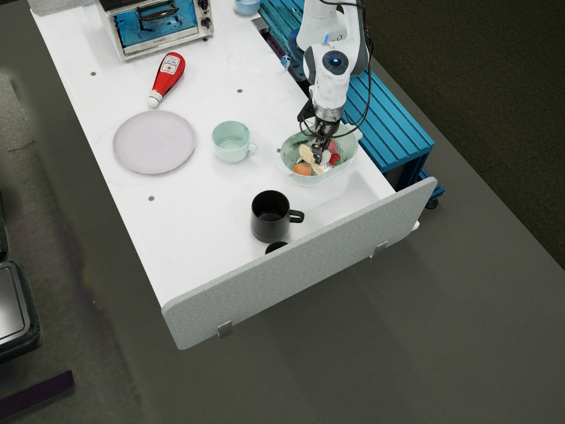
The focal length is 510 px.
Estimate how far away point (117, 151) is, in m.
1.671
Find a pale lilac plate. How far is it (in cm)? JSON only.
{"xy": [149, 141], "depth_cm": 170.2}
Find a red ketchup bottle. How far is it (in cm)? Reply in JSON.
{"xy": [173, 60], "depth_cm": 180.8}
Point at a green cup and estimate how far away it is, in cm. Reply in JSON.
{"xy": [235, 133], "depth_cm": 171.2}
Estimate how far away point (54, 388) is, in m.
1.811
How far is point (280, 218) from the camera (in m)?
1.574
